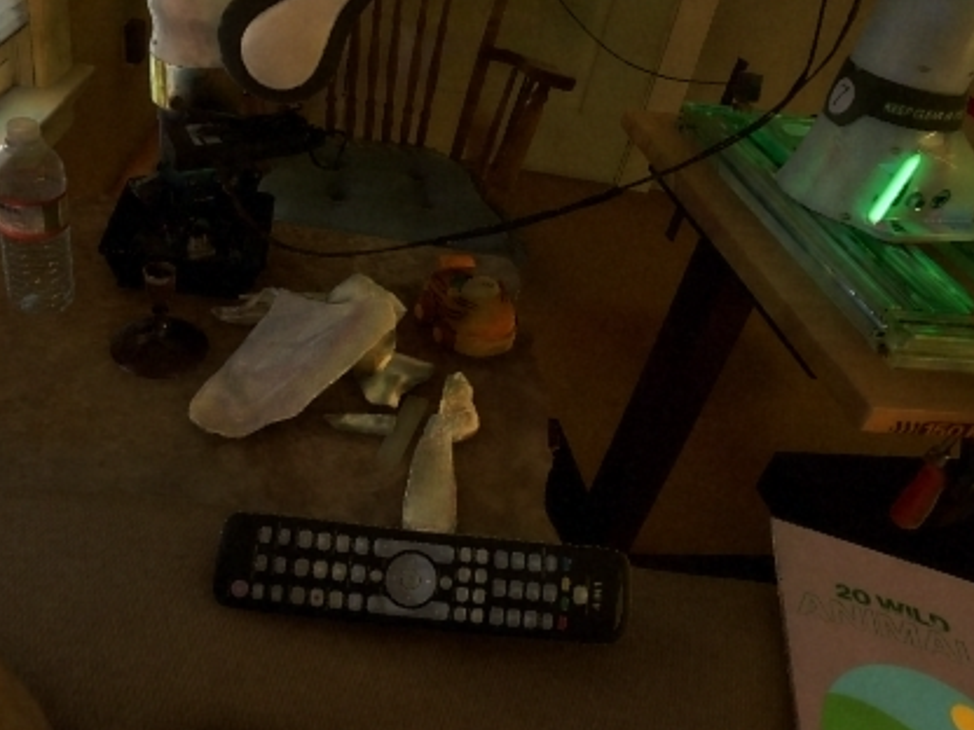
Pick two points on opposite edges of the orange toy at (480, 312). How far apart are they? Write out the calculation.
True size: about 11.6 cm
Edges: (421, 287), (517, 328)
Size in the image = sqrt((517 - 421)^2 + (328 - 287)^2) = 104 px
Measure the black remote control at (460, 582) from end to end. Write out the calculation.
True size: about 21.6 cm
Edges: (215, 558), (631, 600)
Size in the image = sqrt((631 - 215)^2 + (600 - 558)^2) = 418 px
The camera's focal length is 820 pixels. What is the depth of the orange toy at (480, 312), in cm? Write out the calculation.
Depth = focal length * true size / size in the image = 820 * 11.6 / 104 = 91.5 cm
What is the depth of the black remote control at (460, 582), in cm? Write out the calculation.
Depth = focal length * true size / size in the image = 820 * 21.6 / 418 = 42.4 cm
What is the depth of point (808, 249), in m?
0.843
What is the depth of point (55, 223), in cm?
76.1
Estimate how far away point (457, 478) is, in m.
0.737
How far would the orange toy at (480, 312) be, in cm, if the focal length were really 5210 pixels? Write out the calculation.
Depth = focal length * true size / size in the image = 5210 * 11.6 / 104 = 581.1 cm
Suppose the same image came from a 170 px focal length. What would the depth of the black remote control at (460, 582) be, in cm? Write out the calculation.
Depth = focal length * true size / size in the image = 170 * 21.6 / 418 = 8.8 cm
